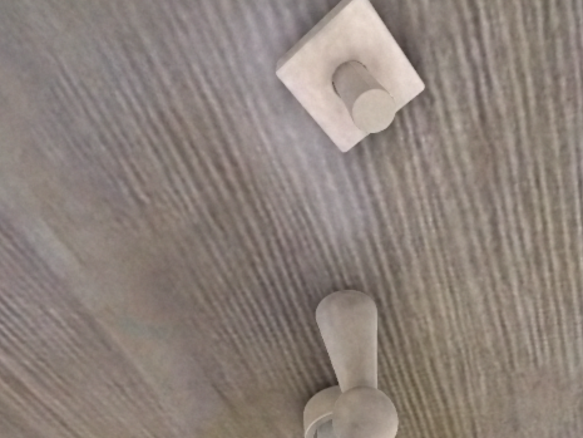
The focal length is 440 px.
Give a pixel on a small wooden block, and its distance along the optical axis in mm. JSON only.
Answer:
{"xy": [354, 18], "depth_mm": 116}

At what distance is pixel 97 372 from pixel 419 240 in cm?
15.0

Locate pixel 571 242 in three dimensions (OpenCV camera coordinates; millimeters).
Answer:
(102, 9, 165)

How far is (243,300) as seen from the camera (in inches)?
6.91

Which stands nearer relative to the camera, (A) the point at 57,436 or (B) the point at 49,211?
(B) the point at 49,211

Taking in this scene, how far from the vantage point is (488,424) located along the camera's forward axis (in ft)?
0.695

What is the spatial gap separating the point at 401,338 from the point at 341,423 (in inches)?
2.61

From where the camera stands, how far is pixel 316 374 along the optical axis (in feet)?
0.640

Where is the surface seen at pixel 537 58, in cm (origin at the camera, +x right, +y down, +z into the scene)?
(7.2, -4.6, 13.5)

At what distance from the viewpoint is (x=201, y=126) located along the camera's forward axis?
0.143 metres

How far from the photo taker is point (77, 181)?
0.151 m

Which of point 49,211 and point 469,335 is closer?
point 49,211

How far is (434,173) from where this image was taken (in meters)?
0.152

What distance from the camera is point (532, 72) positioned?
5.40 inches

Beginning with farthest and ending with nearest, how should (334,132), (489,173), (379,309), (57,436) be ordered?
(57,436)
(379,309)
(489,173)
(334,132)

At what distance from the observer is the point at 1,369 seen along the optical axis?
0.192 metres

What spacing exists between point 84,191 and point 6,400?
12.5cm

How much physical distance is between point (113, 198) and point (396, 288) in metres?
0.110
